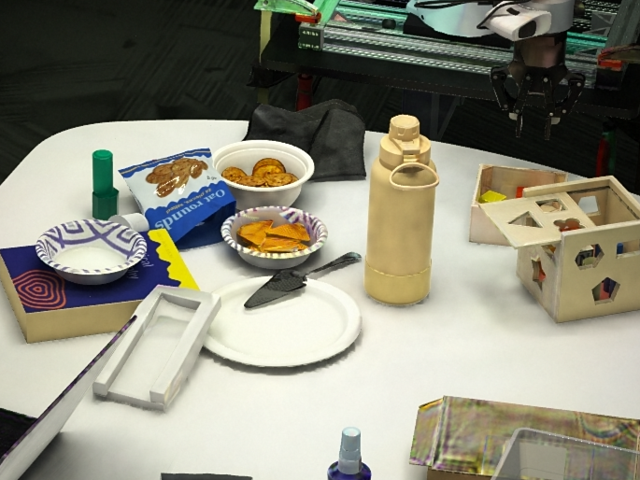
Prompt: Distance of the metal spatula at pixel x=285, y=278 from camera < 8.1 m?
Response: yep

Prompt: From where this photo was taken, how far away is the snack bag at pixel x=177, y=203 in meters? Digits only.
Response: 4.03

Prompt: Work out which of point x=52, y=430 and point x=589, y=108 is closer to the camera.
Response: point x=52, y=430

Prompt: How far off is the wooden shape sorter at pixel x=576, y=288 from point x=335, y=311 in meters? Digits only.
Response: 0.33

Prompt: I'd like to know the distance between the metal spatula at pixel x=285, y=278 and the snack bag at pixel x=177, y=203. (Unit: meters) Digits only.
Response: 0.23

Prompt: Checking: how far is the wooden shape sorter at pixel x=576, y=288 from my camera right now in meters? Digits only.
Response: 3.84

